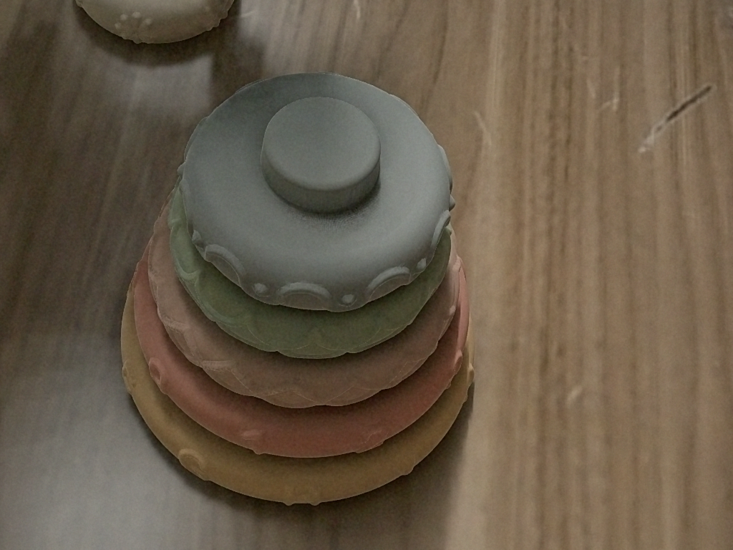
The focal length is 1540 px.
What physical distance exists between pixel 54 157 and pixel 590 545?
0.188 meters

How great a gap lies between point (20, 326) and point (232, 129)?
0.105 m

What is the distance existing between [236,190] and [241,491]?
0.292 ft

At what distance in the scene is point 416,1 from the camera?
496 mm

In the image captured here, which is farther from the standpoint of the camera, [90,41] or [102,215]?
[90,41]

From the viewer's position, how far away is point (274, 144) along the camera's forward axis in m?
0.334

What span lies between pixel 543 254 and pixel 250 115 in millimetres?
128

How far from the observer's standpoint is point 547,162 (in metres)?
0.465

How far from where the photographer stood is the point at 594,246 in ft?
1.475

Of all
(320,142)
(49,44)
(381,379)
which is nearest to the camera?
(320,142)

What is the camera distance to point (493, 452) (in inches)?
16.11

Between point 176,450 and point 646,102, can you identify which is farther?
point 646,102

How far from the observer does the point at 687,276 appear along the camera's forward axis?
0.447 meters

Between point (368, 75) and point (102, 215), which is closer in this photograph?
point (102, 215)

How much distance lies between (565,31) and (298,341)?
0.632 feet

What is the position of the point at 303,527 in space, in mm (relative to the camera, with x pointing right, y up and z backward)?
(-16, -64, -392)

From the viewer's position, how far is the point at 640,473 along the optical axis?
410 millimetres

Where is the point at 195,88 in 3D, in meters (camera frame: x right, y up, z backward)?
(-0.052, 0.056, -0.467)

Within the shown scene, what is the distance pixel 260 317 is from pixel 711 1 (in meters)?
0.237

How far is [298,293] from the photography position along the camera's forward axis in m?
0.332

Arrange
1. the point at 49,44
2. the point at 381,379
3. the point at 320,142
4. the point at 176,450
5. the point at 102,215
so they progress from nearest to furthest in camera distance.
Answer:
the point at 320,142, the point at 381,379, the point at 176,450, the point at 102,215, the point at 49,44

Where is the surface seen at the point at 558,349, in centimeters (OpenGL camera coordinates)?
(5.3, -2.1, -42.9)

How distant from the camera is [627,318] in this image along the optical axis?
437 mm
